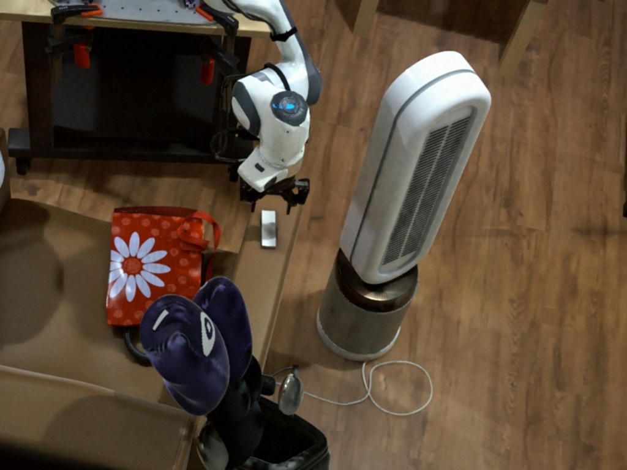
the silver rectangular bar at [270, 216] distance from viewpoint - 2.62 m.
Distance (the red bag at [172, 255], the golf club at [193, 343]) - 0.77 m.
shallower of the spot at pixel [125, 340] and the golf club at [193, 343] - The golf club at [193, 343].
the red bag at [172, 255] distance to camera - 2.75 m.
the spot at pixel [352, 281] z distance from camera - 3.03 m.
